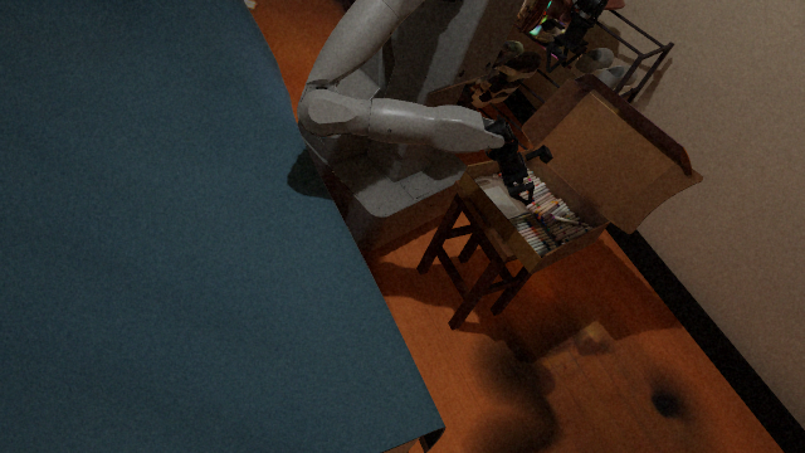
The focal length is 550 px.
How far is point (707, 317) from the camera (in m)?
2.14
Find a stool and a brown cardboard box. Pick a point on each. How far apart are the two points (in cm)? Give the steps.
Stool: pixel (510, 285), depth ≈ 181.7 cm
Brown cardboard box: pixel (584, 141), depth ≈ 170.0 cm
Offset across the image ≈ 50.2 cm
Depth offset = 181.7 - 170.0 = 11.7 cm
Distance = √(offset across the image² + depth offset²) = √(50.2² + 11.7²) = 51.5 cm
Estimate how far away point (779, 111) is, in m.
1.81
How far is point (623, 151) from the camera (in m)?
1.63
